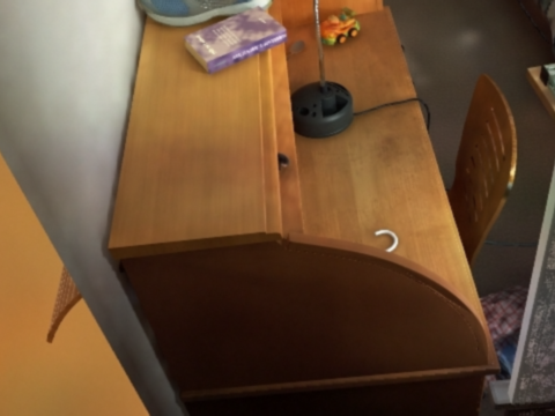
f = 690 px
- The purple book — real length?
- Approximately 17 cm
- Say the depth of the purple book.
- Approximately 127 cm
- Please report the distance between the lens and the wooden chair.
- Approximately 173 cm
